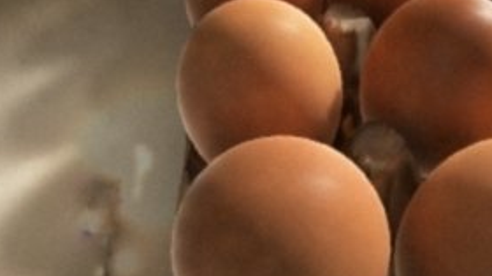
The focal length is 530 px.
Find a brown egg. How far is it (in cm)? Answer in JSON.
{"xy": [274, 246], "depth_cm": 8.2}
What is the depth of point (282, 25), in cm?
11.0
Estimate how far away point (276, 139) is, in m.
0.094
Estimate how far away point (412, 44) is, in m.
0.108
